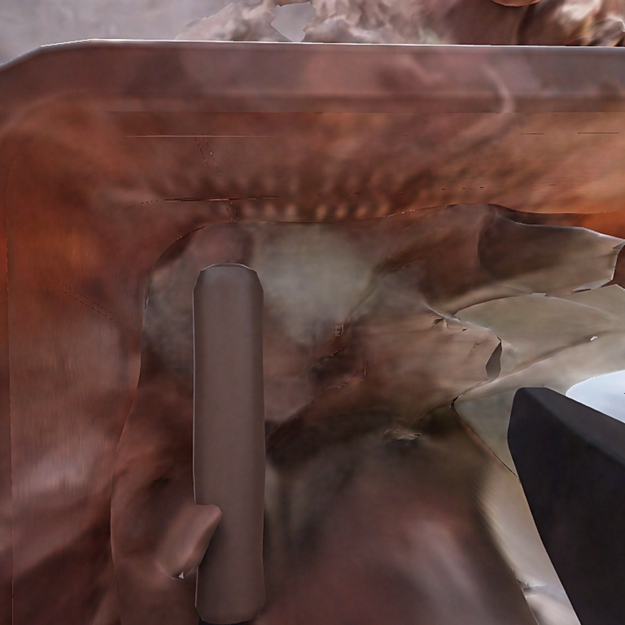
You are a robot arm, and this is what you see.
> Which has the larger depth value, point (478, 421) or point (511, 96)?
point (478, 421)
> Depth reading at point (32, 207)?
12.8 cm
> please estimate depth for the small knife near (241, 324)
13.3 cm
